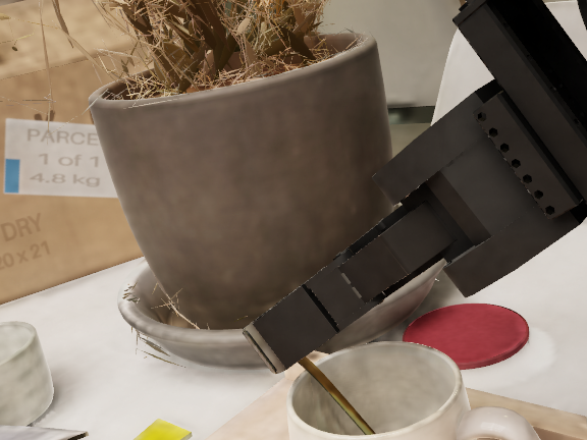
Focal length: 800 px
Give me the depth of the thin stick near column 334, row 395.
About 393 mm
Give me the range from the camera to the grey pot saucer near column 152, row 311.
About 653 mm
Checking: how far is the point at column 450, row 341 from my camera right now?
About 555 mm
Is the camera closer to the point at column 7, row 402 than to the point at column 81, row 16?
Yes
